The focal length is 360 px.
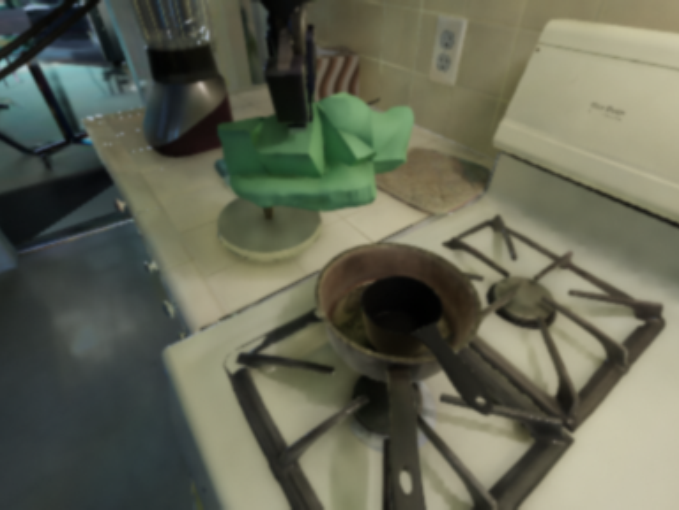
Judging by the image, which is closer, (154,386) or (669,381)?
(669,381)

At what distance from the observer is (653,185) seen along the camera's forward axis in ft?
1.295

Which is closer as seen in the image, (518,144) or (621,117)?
(621,117)

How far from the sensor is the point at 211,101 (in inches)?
27.53

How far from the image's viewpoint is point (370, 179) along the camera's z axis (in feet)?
1.088

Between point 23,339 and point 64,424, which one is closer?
point 64,424

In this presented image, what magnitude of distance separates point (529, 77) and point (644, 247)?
0.270m

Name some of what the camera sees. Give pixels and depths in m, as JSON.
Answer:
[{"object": "green cloth", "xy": [317, 177], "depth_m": 0.341}, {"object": "blender jug", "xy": [170, 22], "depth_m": 0.609}, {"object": "burner grate", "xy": [497, 388], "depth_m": 0.354}, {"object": "small black measuring cup", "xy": [411, 312], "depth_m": 0.385}]

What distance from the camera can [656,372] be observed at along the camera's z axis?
0.371 m

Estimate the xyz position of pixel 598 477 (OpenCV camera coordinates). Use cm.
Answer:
(21.6, 18.5, 29.5)

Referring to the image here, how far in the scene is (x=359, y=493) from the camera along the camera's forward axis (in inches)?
11.83

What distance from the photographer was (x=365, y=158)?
1.094 ft

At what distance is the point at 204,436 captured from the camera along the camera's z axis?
1.044ft

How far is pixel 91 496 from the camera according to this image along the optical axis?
108.6cm

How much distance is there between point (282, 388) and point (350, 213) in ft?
0.980

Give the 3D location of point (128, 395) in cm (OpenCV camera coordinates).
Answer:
(-76.5, 50.8, 132.2)

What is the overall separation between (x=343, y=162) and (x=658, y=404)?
386mm

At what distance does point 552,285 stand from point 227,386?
1.414 feet
